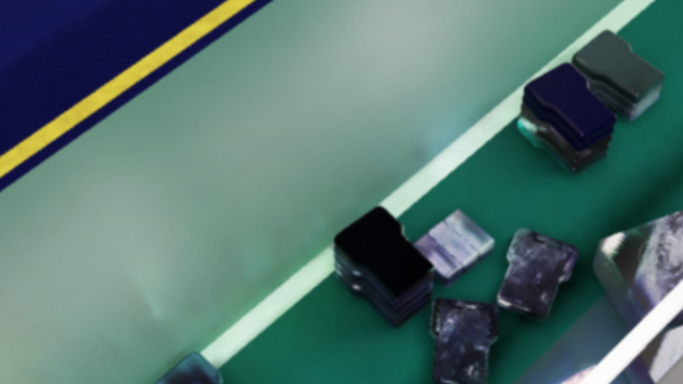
At what distance from the camera does the shell at (602, 52) appear? Report lengths in metres. No need to be exact. Tell me briefly.
2.2 meters.
I want to know how far the dark board at (537, 251) is from the camera. Report lengths in metres. No need to be exact. Tell me briefly.
2.0 meters, roughly.
I need to know if the spot at pixel (411, 184) is closer than 5 meters to the camera. (Y/N)
Y
How far from the camera would you say the spot at pixel (318, 196) is? Report lengths in metres. No need to be exact. Answer in a sentence.
The spot at pixel (318, 196) sits about 2.1 meters away.
Estimate the camera's range to the spot at pixel (247, 338). Report lengths in metres. No need to be exact. Answer in a sentence.
I'd estimate 2.0 meters.
